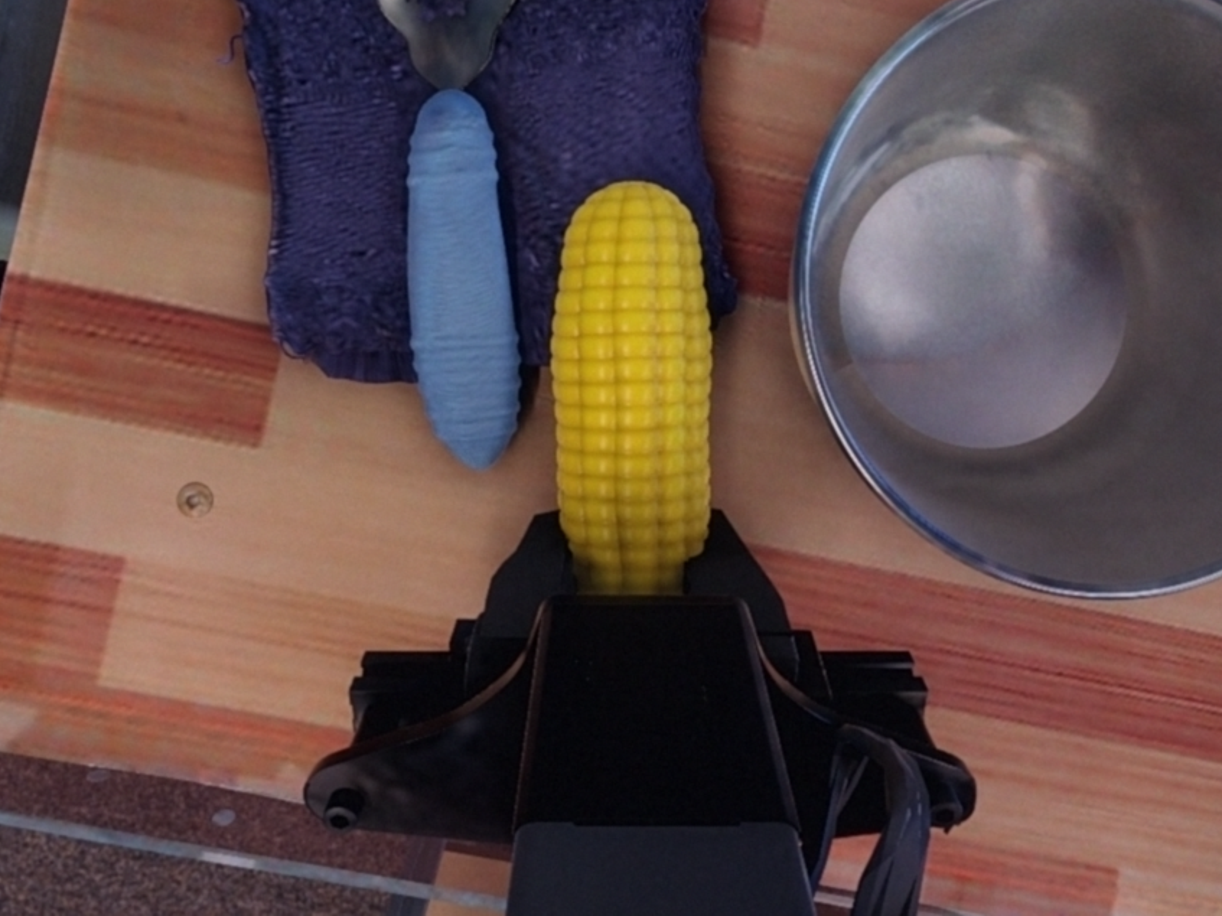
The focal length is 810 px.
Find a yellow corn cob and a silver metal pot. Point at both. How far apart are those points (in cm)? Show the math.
Yellow corn cob: pixel (626, 466), depth: about 15.4 cm
Silver metal pot: pixel (1012, 169), depth: about 19.7 cm
Difference across the image: about 11.5 cm
Depth difference = 19.7 - 15.4 = 4.3 cm
Total distance = sqrt(difference across the image^2 + depth difference^2) = sqrt(11.5^2 + 4.3^2) = 12.3 cm
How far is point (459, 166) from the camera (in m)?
0.17
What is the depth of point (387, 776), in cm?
12.0
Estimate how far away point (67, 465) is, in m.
0.19
